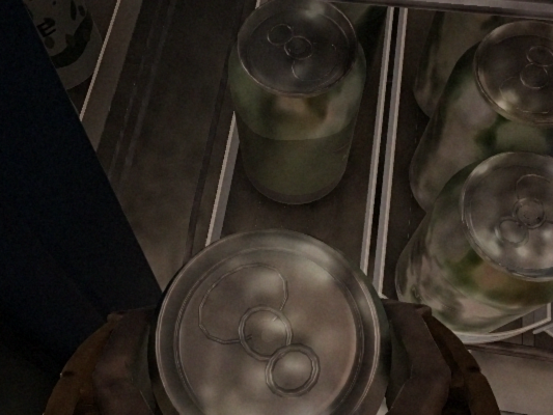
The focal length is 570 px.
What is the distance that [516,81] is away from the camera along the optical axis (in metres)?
0.25

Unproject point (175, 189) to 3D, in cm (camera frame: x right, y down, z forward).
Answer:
(-7.9, -1.4, 44.5)

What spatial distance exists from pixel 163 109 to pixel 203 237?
0.13 meters

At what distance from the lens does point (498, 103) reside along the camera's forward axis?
24.4cm

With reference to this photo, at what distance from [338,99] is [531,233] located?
98 mm

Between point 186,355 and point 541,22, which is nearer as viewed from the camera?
point 186,355

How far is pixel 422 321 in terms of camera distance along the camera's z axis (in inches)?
6.31

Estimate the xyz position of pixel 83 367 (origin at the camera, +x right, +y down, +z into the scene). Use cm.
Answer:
(-5.0, 4.1, 14.6)

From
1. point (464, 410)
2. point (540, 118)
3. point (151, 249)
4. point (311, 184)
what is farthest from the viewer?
point (151, 249)

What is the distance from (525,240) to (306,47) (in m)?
0.12

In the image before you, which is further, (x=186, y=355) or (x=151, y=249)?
(x=151, y=249)

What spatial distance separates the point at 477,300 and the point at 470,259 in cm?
2.3

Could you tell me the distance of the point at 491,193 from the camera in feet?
0.75

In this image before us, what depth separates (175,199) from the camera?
44.0 cm

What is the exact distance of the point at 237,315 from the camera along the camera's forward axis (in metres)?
0.14

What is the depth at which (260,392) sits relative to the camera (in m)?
0.14

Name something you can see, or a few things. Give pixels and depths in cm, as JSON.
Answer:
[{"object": "green can", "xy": [544, 211], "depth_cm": 22.4}]

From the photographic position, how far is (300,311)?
14.2cm
